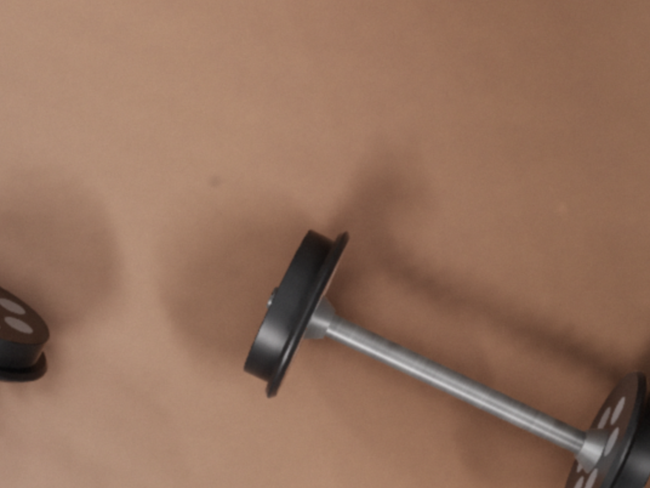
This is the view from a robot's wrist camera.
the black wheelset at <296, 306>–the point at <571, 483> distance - 0.105m
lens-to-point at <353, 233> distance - 0.433m
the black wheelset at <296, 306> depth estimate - 0.387m
